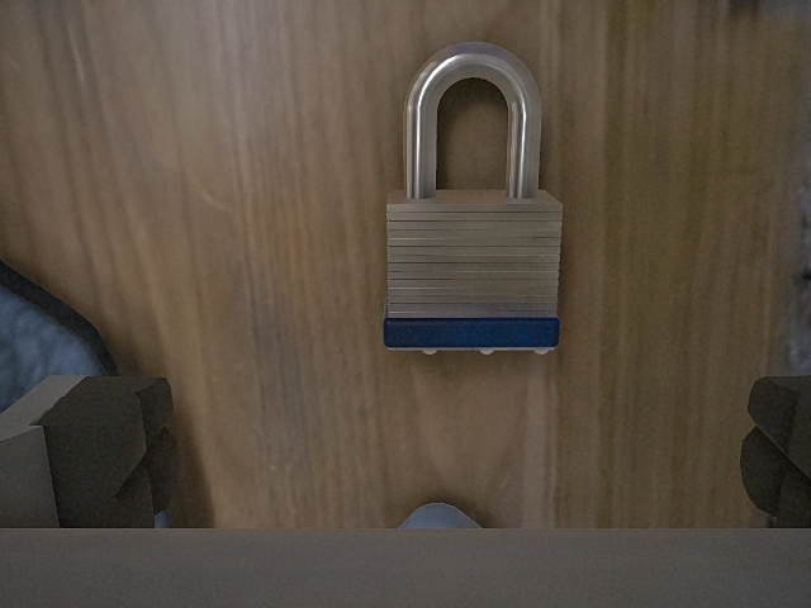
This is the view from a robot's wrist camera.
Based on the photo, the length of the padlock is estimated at 73 millimeters.
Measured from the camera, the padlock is 173 millimeters away.
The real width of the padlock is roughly 41 millimeters.
